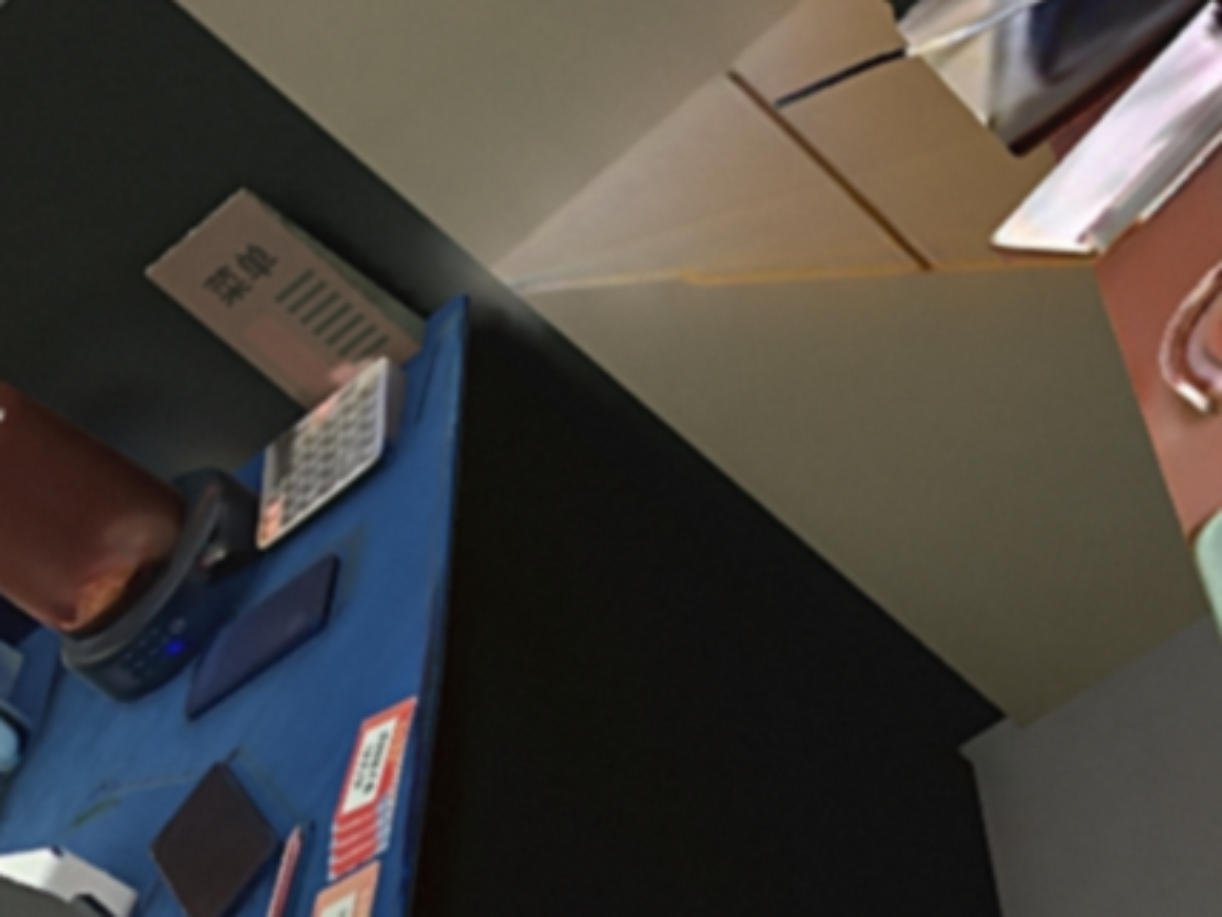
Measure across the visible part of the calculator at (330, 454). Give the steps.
Real size ≈ 15.5 cm
Edges: (260, 509), (405, 397)
Size in pixels = √((405 − 260)² + (509 − 397)²) = 183 px
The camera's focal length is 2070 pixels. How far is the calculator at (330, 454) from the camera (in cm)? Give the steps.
Depth = focal length × real size / size in pixels = 2070 × 15.5 / 183 = 175.3 cm
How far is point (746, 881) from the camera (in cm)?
164.3
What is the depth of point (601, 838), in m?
1.512
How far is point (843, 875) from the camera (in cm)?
178.0
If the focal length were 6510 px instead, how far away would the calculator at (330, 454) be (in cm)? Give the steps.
Depth = focal length × real size / size in pixels = 6510 × 15.5 / 183 = 551.4 cm
